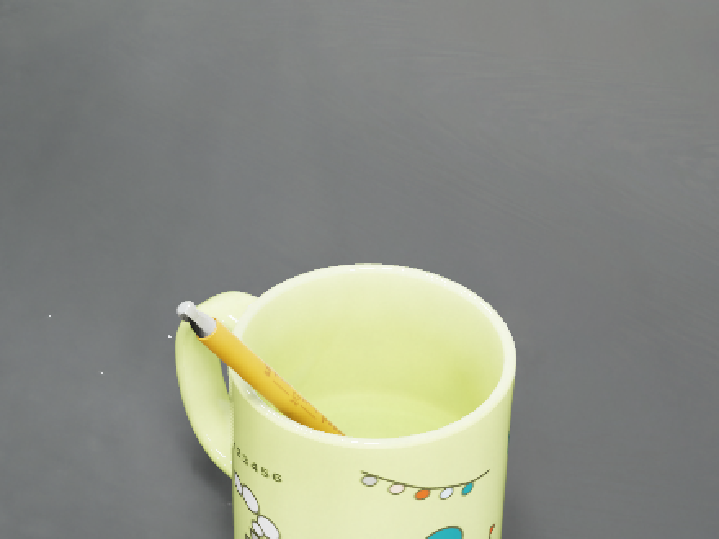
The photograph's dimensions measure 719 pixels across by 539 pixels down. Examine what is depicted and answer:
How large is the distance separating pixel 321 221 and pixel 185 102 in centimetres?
9.9

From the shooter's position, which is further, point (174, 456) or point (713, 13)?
point (713, 13)

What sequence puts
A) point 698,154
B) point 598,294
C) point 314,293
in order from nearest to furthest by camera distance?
point 314,293 < point 598,294 < point 698,154

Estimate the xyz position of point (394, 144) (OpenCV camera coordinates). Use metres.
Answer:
(0.014, -0.050, 0.980)

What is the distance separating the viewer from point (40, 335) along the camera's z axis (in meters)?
0.879

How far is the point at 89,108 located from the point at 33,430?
0.199m

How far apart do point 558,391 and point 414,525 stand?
160 mm

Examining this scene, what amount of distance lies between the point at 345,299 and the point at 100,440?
0.399ft

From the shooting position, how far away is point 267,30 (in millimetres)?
1047

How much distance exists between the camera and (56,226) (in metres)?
0.932

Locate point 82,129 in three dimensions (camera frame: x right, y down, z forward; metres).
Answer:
(-0.111, -0.056, 0.984)

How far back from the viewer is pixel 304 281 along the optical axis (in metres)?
0.751

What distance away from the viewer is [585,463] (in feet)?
2.722

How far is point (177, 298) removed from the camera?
89.8 cm

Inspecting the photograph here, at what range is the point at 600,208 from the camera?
0.947 metres

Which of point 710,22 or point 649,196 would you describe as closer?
point 649,196

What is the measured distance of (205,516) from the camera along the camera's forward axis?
805 millimetres
